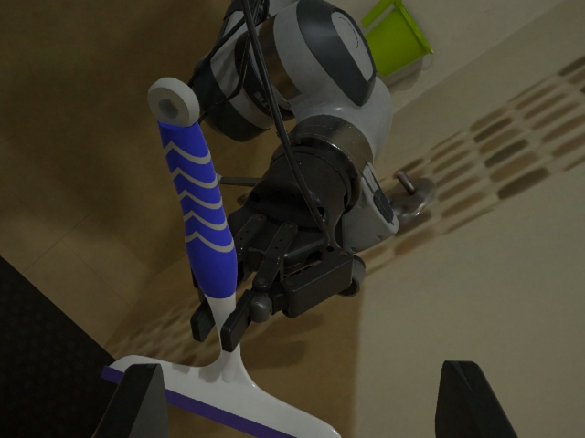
> Is it the shower valve at (411, 204) or the green plastic mug at (400, 28) that's farther from the camera?
a: the green plastic mug
b: the shower valve
a
> So which is further, pixel (328, 46) or pixel (90, 434)?
a: pixel (328, 46)
b: pixel (90, 434)
b
> Please compute the straight-line distance between the green plastic mug at (400, 28) and the shower valve at (411, 204).
a: 470mm
b: 323mm
c: 222mm
d: 684mm
a
